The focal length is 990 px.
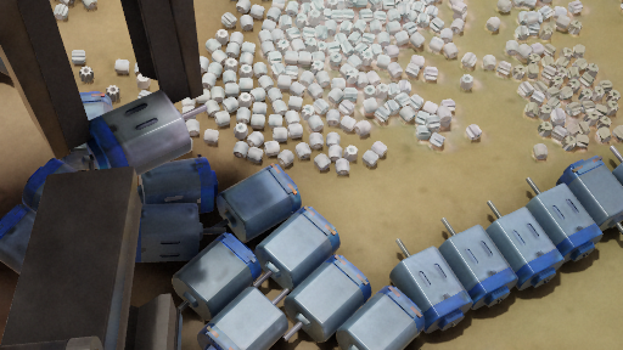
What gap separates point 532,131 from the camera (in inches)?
15.52

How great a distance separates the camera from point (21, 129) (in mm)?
360

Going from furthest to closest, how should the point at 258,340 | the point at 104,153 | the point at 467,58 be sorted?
the point at 467,58
the point at 258,340
the point at 104,153

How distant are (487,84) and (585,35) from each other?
5.6cm

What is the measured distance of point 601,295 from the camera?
0.360 metres

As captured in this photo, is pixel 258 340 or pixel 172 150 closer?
pixel 172 150

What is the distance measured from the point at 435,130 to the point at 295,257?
8.6 cm

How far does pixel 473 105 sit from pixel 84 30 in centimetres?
15.7

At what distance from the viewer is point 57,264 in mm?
206

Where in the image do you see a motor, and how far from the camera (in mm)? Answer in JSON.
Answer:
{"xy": [153, 136], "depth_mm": 272}

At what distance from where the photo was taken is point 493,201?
14.73 inches

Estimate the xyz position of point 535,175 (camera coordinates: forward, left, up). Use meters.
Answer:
(0.383, -0.087, 0.000)

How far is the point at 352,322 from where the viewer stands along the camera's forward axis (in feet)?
1.061

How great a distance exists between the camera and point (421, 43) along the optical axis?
0.404 m

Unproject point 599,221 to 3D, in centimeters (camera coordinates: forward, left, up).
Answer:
(36.3, -10.6, -1.7)

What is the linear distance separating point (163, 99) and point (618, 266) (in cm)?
18.8

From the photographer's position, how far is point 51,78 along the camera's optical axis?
25.8 centimetres

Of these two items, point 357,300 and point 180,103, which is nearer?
point 357,300
